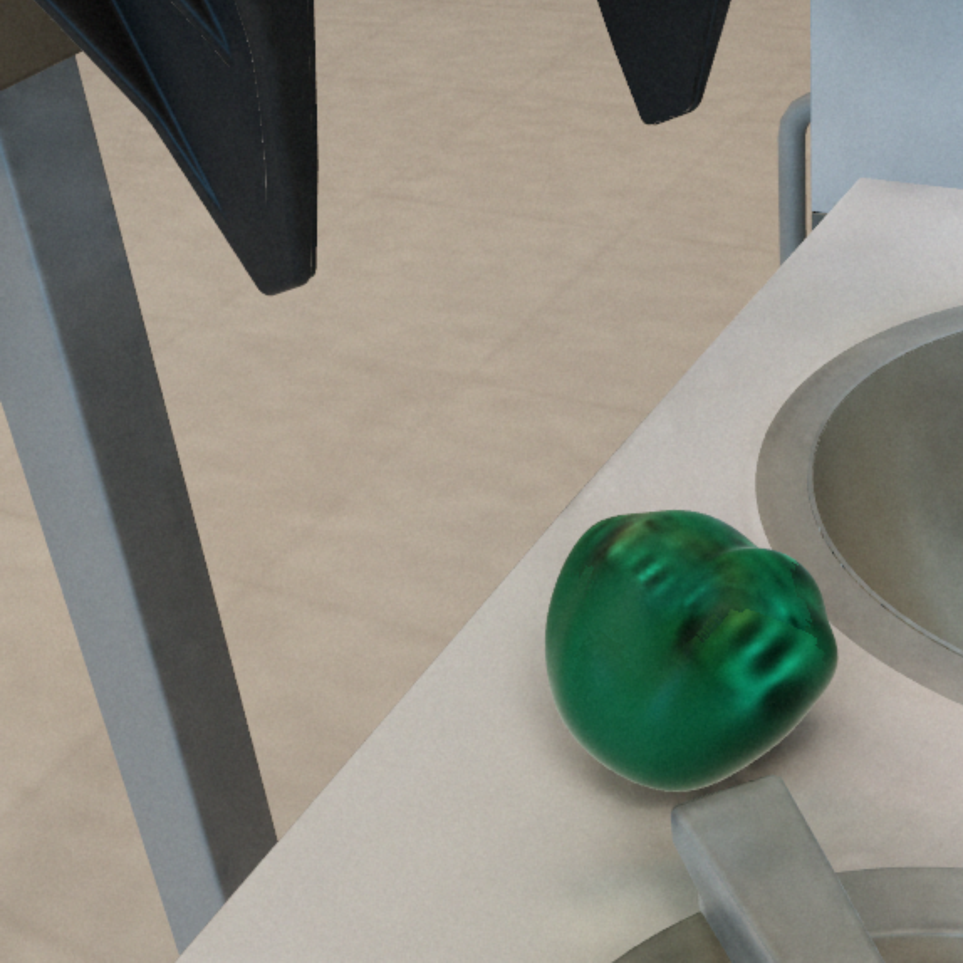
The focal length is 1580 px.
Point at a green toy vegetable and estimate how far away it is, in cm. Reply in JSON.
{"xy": [675, 604], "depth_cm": 24.2}
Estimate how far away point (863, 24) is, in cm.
43.2
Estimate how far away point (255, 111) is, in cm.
19.5
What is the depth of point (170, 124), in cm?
21.0
